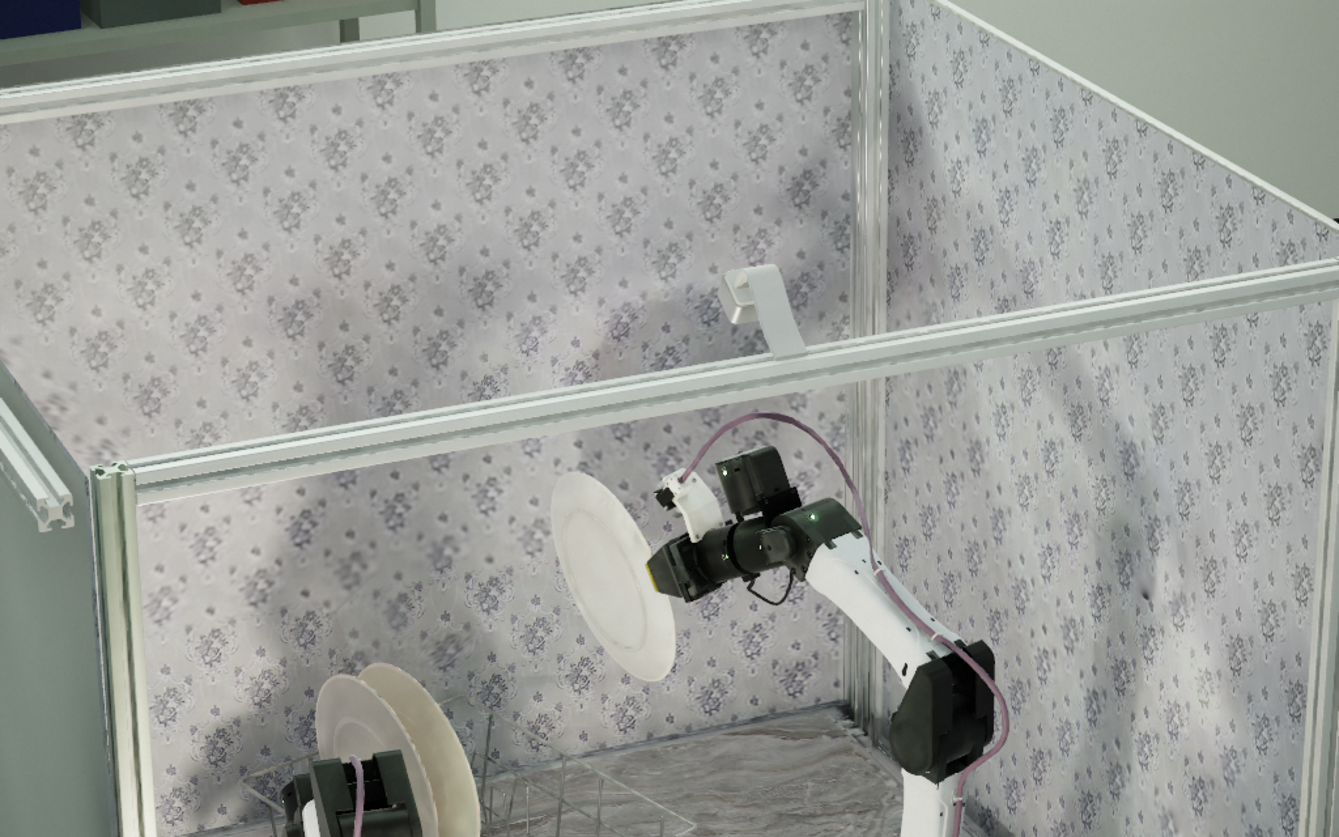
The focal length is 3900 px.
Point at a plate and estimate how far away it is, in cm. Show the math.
Pixel: (613, 612)
Endpoints: (563, 476), (664, 678)
Span in the image = sqrt((664 - 563)^2 + (678 - 476)^2) = 226 px
Actual span: about 25.1 cm
Distance = focal length * actual span / span in the image = 3900 * 25.1 / 226 = 433.1 cm
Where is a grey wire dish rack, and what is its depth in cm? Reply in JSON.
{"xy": [485, 756], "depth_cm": 460.6}
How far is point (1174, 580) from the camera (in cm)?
414.1
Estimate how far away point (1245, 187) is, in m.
3.87
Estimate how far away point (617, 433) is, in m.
4.63
